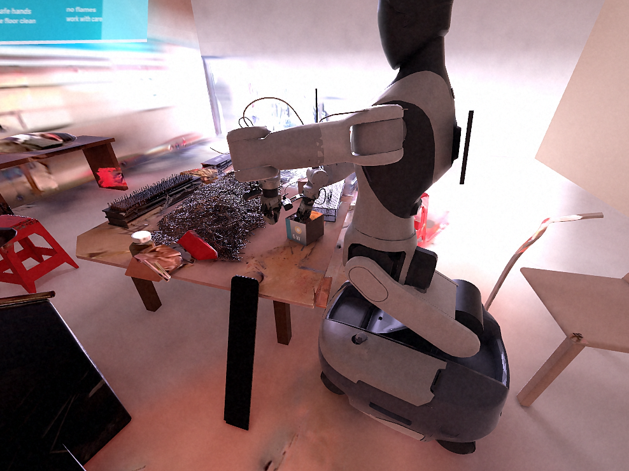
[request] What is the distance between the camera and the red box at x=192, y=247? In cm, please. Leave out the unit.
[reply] 115.3
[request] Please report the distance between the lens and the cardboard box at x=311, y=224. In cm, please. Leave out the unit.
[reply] 119.5
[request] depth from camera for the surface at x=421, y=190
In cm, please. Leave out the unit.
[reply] 75.6
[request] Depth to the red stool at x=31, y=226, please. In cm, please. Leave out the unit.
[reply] 162.4
